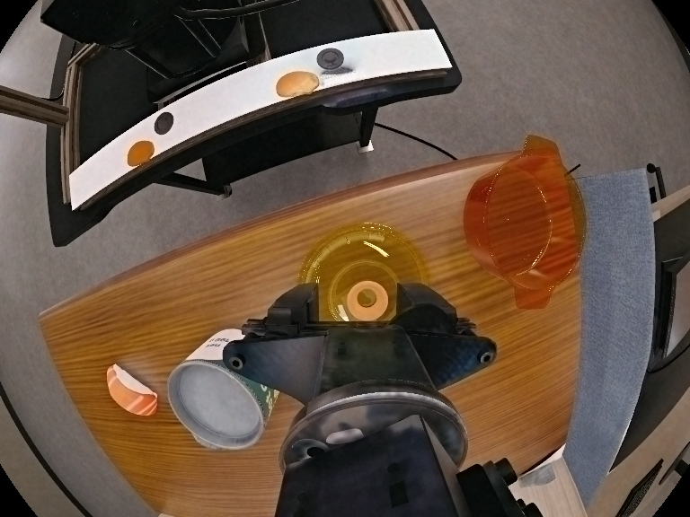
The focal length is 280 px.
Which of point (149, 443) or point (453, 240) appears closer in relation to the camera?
point (453, 240)

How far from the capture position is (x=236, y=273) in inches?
7.04

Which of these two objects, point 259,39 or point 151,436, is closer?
point 259,39

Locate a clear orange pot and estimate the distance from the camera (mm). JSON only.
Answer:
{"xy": [524, 220], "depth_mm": 169}

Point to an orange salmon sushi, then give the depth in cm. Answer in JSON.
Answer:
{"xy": [145, 398], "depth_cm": 18.1}

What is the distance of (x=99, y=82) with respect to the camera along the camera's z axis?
19.4cm

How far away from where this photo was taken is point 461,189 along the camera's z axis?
170 mm

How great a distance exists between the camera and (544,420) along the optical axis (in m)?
0.194

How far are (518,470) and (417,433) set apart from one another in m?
0.329

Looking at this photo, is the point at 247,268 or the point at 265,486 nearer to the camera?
the point at 247,268

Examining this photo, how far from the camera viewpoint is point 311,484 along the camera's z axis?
1.40 inches

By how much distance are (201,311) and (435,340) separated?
0.544ft

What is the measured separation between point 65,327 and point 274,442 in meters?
0.267

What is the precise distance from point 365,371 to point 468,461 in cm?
24.5

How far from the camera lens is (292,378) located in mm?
92

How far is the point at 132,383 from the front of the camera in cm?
18.2

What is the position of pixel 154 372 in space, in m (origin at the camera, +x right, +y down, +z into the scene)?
(-0.170, 0.101, 0.191)

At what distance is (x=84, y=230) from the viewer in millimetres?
226

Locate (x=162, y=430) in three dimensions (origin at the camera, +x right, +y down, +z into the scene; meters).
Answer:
(-0.187, 0.176, 0.201)
